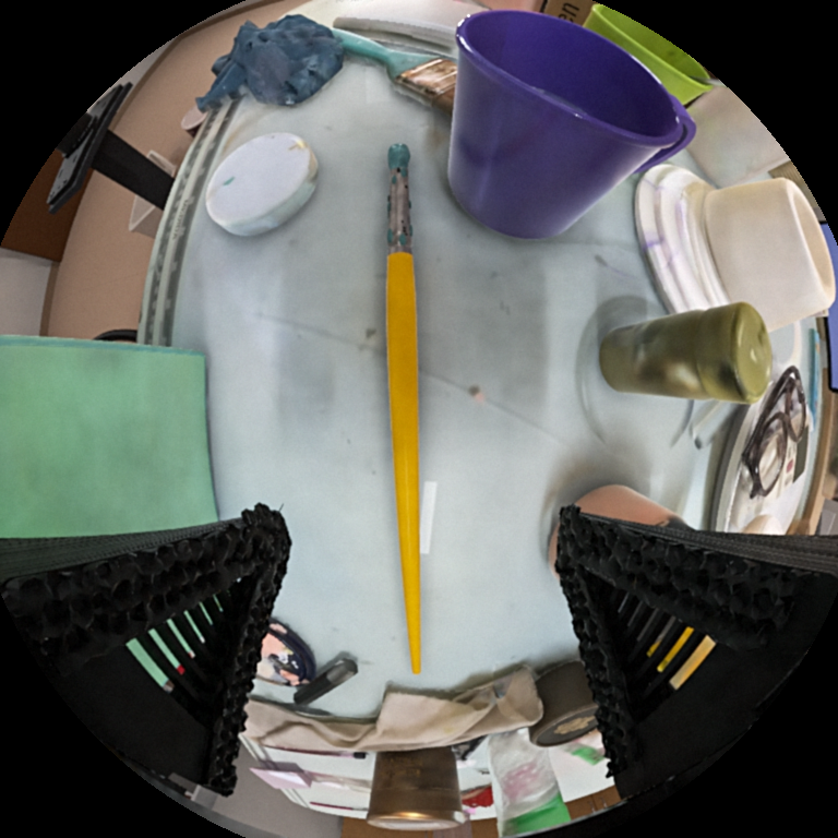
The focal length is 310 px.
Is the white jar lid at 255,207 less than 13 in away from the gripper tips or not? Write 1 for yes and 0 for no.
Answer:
1
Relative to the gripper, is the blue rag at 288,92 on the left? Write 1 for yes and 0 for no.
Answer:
1
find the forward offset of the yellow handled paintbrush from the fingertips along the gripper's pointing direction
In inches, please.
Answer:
Approx. 2.5 in.
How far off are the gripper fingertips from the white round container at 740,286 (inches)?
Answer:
Approximately 8.8 in.
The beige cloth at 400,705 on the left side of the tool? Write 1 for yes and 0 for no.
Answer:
1
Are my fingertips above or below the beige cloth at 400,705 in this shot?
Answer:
In the shot, the fingertips are above the beige cloth at 400,705.
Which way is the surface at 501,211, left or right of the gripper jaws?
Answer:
Should be right.
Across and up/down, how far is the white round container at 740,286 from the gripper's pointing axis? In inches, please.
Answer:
The gripper should go 7.6 in right and 4.1 in up.
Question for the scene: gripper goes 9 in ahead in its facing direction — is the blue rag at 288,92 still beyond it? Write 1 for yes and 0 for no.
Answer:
0
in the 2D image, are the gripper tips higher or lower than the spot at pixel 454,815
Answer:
In the 2D image, the gripper tips appear higher than the spot at pixel 454,815.
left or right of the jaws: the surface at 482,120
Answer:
Right for the surface at 482,120.
